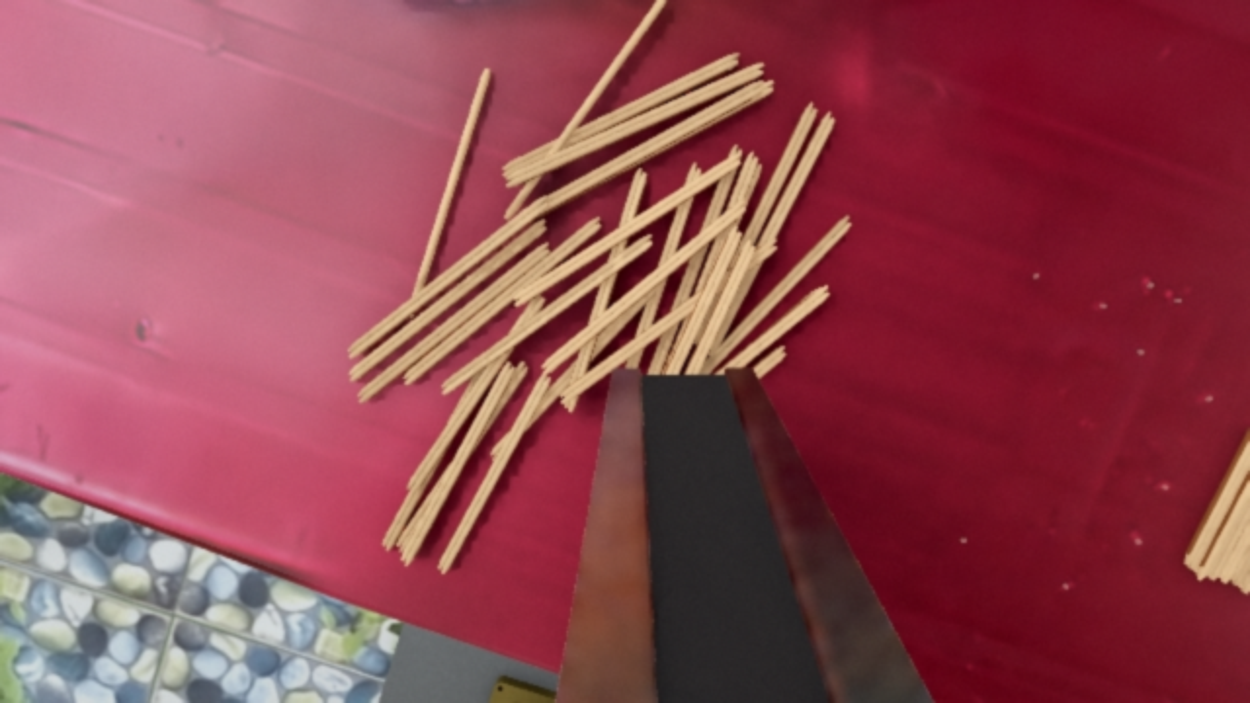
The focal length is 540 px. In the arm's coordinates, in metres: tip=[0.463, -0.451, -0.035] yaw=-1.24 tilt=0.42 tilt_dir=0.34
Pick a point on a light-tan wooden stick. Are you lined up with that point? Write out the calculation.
Light-tan wooden stick: pixel (418, 532)
Spot straight below the gripper: (666, 398)
Offset right in the picture ≈ -0.058 m
Offset up in the picture ≈ -0.032 m
Picture right, in the arm's axes = (cos(yaw), sin(yaw)) = (cos(-1.24), sin(-1.24)) = (0.325, -0.946)
Picture up, in the arm's axes = (-sin(yaw), cos(yaw)) = (0.946, 0.325)
Move = offset right · picture right + offset up · picture up = -0.058 · (0.325, -0.946) + (-0.032) · (0.946, 0.325) = (-0.049, 0.044) m
Goal = tip + move = (0.463, -0.451) + (-0.049, 0.044) = (0.414, -0.407) m
Distance to move = √((-0.049)² + 0.044²) = 0.066 m
Lined up (within 0.02 m)? 0.066 ≥ 0.02, so no
